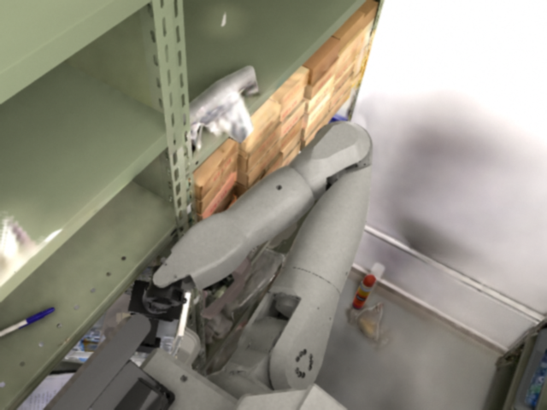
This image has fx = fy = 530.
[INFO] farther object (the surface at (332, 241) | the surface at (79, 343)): The surface at (79, 343).
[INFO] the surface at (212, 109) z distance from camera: 1.015 meters.
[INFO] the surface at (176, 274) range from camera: 0.911 meters.
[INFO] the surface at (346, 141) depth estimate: 1.005 meters.
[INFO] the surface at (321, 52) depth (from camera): 1.324 meters.
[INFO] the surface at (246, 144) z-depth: 1.127 meters.
